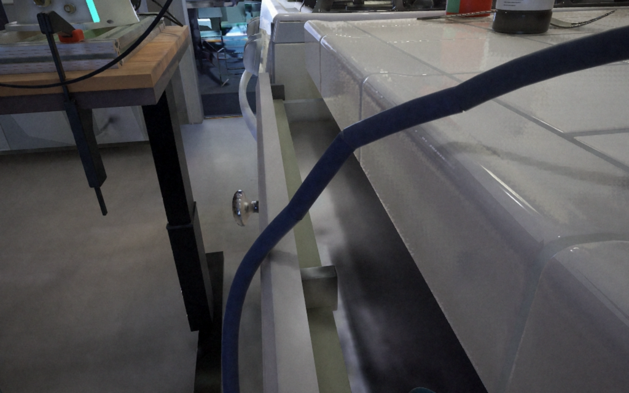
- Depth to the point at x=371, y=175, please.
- It's about 213 millimetres away.
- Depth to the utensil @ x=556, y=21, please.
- It's about 373 millimetres away.
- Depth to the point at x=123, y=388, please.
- It's about 1098 millimetres away.
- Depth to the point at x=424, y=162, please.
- It's about 138 millimetres away.
